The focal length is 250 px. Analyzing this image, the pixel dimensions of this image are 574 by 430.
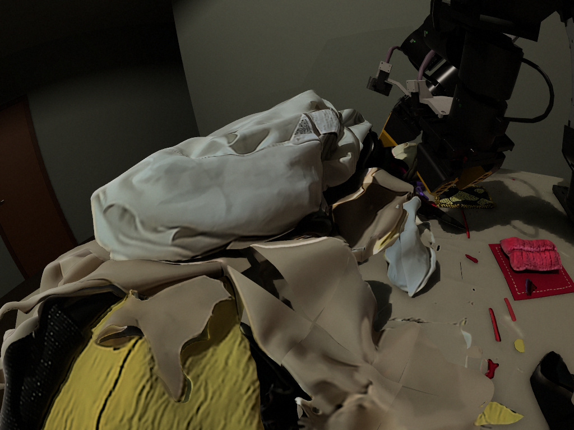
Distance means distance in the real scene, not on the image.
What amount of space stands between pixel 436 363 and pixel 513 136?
1.293 m

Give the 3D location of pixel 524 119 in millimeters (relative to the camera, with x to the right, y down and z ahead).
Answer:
(199, -80, 134)

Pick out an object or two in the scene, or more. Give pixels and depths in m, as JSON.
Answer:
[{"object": "white cloth", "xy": [404, 266], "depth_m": 0.246}, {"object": "white garment", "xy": [269, 190], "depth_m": 0.199}]

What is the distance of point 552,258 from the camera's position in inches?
7.06

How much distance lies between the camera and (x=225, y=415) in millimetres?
107

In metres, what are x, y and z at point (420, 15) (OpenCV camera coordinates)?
(0.651, -0.974, 0.837)

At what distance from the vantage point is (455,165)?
0.217 m

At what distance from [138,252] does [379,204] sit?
11.35 inches

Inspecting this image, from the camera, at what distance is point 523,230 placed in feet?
0.884

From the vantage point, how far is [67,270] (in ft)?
0.877

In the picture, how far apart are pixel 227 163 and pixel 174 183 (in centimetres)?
4.7

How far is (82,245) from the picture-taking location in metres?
0.433

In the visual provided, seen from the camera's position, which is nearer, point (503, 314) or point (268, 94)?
point (503, 314)

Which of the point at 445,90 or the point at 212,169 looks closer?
the point at 212,169

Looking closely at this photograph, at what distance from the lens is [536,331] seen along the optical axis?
0.141 metres

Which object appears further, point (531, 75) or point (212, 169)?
point (531, 75)

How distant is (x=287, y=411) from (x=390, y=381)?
3.22 inches

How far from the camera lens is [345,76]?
1253 millimetres
